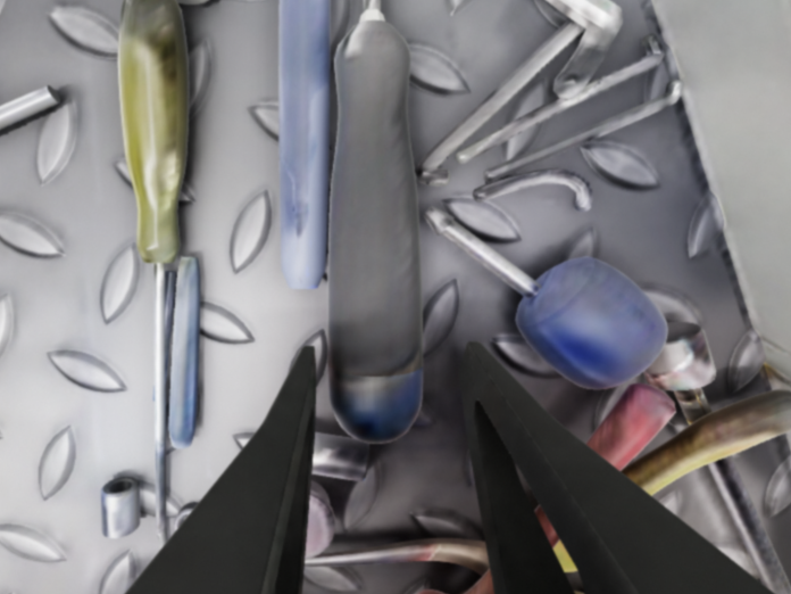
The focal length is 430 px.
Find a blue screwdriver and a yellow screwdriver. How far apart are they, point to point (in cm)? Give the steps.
Blue screwdriver: at (307, 36), depth ≈ 11.8 cm
Yellow screwdriver: at (165, 49), depth ≈ 11.7 cm
Offset across the image ≈ 3.9 cm
Depth offset = 11.8 - 11.7 = 0.1 cm
Distance = sqrt(offset across the image^2 + depth offset^2) = sqrt(3.9^2 + 0.1^2) = 3.9 cm
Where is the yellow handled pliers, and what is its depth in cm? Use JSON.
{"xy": [729, 421], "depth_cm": 12.4}
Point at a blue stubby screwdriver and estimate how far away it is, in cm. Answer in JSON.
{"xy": [612, 321], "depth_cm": 11.0}
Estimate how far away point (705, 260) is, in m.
0.14
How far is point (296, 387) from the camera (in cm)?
9.7
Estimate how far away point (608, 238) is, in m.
0.14
